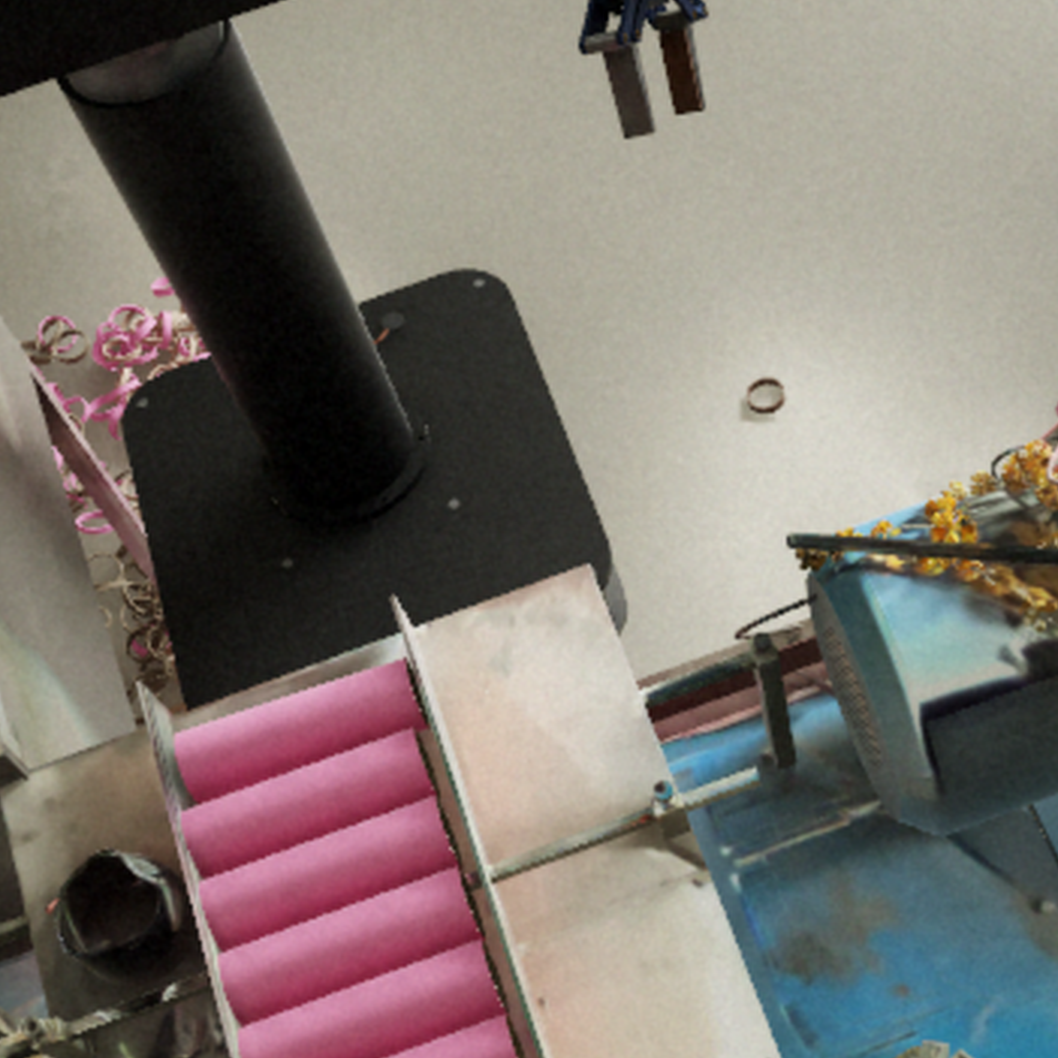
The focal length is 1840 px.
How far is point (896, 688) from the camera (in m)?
1.231
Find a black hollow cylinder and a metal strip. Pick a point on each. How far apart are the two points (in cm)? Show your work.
Black hollow cylinder: at (94, 917), depth: about 127.8 cm
Metal strip: at (173, 785), depth: about 127.4 cm
Difference in the image plane: about 10.8 cm
Depth difference = 127.8 - 127.4 = 0.4 cm
Total distance = sqrt(difference in the image plane^2 + depth difference^2) = sqrt(10.8^2 + 0.4^2) = 10.8 cm
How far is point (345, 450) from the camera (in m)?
1.971
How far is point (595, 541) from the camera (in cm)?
199.5
